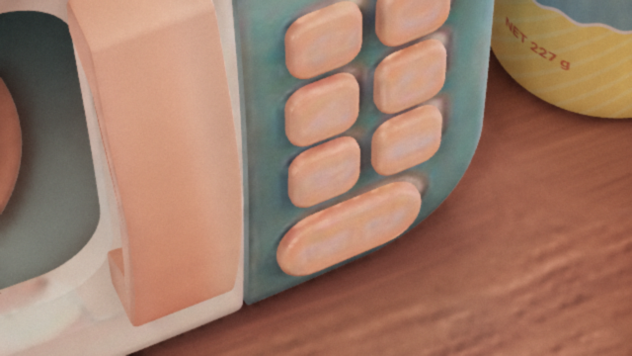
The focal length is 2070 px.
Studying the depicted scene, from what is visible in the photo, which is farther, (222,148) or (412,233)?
(412,233)

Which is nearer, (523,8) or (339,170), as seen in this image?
(339,170)

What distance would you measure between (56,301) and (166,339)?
0.127ft

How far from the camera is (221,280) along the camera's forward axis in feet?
1.498

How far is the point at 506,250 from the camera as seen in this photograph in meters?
0.509

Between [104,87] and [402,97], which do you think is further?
[402,97]

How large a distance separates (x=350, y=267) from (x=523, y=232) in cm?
4.4

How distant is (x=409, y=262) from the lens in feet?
1.662

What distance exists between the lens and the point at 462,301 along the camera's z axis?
500 mm

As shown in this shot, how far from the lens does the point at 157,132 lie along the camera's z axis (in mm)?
403

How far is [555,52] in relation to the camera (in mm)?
518

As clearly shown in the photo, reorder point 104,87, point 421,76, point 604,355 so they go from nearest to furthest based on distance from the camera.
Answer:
point 104,87 < point 421,76 < point 604,355

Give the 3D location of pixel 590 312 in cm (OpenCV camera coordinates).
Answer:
(6.6, 3.2, 49.8)

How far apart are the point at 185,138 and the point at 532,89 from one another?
15.2cm

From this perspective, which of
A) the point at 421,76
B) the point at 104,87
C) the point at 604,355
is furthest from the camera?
the point at 604,355

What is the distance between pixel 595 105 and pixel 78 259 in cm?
14.4

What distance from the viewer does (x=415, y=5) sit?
432 millimetres

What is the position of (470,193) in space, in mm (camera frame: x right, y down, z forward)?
(39, 4, 519)

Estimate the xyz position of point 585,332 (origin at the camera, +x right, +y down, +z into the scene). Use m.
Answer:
(0.064, 0.037, 0.494)

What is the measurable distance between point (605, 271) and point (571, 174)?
0.098 ft

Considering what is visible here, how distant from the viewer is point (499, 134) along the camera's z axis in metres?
0.530

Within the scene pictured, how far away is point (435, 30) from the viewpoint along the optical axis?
447mm

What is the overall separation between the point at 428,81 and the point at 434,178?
1.65 inches
